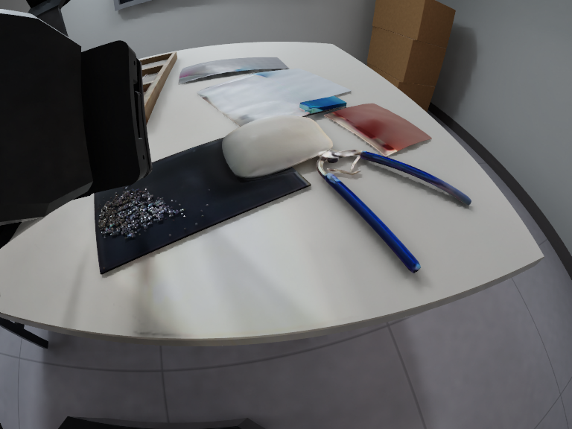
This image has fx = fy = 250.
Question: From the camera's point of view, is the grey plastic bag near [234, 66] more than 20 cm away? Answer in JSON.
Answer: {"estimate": true}

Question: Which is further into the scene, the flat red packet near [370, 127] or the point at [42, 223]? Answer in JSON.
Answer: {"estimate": "flat red packet near [370, 127]"}

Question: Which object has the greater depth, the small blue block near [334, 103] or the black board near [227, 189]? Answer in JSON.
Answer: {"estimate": "small blue block"}

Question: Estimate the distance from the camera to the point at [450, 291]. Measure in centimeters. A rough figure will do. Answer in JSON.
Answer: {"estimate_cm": 14}

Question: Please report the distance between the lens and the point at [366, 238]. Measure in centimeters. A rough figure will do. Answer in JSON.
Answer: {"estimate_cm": 17}

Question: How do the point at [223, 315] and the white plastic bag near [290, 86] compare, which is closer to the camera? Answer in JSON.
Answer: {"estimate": "point at [223, 315]"}

